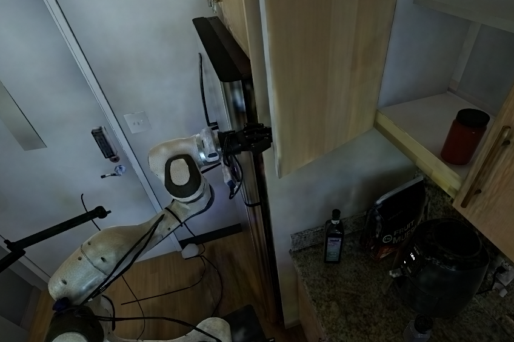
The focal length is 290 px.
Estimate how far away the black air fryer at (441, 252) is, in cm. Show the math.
Actual span ~ 31.8 cm
Edges: (424, 221), (468, 303)
Span in pixels = sqrt((468 - 424)**2 + (303 - 221)**2) = 93 px
Distance = focal length * actual span / span in pixels = 290 * 31.8 / 93 = 99.2 cm
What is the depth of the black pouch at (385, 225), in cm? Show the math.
Actual span ~ 40.0 cm
Edges: (364, 251), (423, 179)
Span in pixels = sqrt((423 - 364)**2 + (251 - 179)**2) = 93 px
Distance = focal length * actual span / span in pixels = 290 * 40.0 / 93 = 124.7 cm
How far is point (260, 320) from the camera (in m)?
2.022
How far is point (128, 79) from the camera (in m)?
1.523
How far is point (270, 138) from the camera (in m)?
0.768
